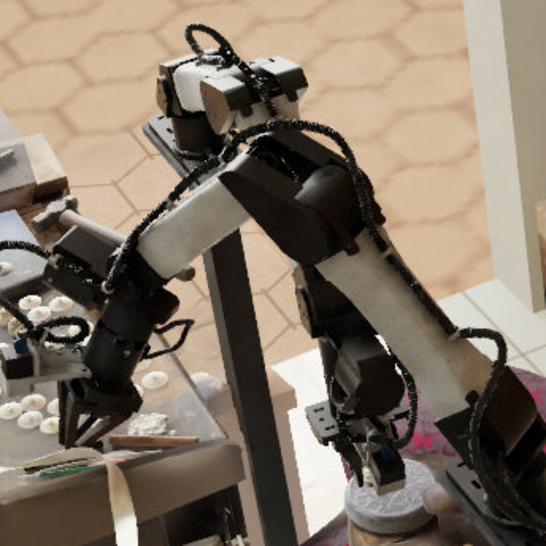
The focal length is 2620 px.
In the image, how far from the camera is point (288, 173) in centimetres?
252.4

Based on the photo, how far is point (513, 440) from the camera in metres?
2.51

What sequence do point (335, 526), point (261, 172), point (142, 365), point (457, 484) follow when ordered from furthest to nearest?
point (335, 526) → point (142, 365) → point (457, 484) → point (261, 172)

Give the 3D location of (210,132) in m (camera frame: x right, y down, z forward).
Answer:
(-0.076, -0.170, 3.163)

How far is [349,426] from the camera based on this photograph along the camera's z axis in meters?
2.83

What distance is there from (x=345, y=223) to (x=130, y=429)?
1.503ft

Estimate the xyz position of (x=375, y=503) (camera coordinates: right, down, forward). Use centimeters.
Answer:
(11.3, 25.4, 289.6)

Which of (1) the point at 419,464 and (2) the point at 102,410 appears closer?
(2) the point at 102,410

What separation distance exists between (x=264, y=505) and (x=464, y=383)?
3.464 ft

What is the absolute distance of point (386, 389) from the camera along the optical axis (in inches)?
107.86

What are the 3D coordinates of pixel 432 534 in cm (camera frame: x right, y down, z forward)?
(17.4, 28.4, 286.9)

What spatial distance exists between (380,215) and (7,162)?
33.20 inches

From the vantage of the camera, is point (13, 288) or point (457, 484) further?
point (13, 288)

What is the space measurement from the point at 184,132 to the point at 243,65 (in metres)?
0.38

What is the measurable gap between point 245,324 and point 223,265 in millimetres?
100

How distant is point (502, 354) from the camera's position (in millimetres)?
2467

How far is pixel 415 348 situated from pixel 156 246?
0.29 m

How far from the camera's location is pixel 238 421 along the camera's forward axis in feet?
11.32

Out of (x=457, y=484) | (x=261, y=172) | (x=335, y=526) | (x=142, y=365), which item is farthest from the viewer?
(x=335, y=526)

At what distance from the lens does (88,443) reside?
2.76 metres

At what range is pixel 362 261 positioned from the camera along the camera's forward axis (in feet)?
8.10

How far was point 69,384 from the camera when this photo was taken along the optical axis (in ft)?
8.97
